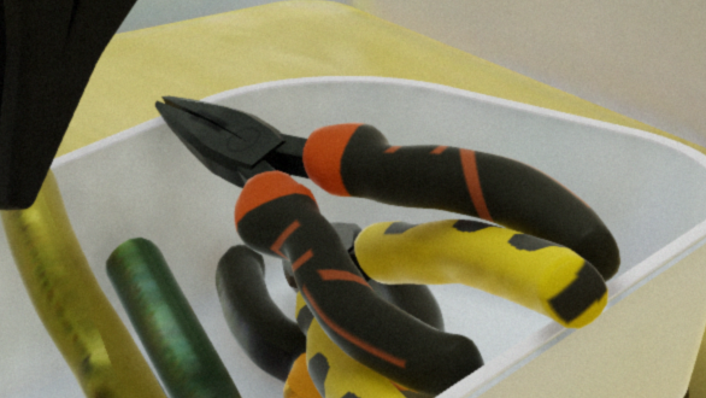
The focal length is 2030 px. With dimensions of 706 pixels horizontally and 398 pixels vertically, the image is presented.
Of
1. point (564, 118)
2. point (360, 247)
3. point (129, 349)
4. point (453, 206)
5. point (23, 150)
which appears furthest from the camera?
point (564, 118)

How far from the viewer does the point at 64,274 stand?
47.2 cm

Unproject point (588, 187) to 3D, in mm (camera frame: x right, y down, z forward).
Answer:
(66, -3, 570)

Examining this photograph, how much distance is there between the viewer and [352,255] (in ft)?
1.782

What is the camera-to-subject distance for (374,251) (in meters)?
0.526

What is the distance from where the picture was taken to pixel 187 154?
1.903 ft

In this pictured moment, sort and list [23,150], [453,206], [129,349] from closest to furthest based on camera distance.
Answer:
[23,150] < [129,349] < [453,206]

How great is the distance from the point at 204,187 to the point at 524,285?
0.547ft

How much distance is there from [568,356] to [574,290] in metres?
0.025

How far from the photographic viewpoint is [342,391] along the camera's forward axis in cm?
45.9

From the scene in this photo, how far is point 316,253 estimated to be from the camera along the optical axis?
1.588 feet

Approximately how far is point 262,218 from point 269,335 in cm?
4.6

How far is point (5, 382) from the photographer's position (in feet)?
1.735

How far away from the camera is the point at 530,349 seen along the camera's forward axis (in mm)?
435

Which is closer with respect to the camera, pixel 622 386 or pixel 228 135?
pixel 622 386

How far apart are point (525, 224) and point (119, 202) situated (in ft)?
0.448

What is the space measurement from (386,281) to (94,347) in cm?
10.0

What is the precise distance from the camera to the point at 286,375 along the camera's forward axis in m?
0.534

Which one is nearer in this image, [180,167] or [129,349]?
[129,349]

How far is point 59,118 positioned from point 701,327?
7.71 inches

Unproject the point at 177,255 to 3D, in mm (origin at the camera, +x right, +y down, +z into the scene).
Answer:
(-50, 16, 579)

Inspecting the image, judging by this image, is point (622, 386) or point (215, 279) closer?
point (622, 386)

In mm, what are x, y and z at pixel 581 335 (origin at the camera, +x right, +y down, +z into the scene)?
(51, 30, 452)
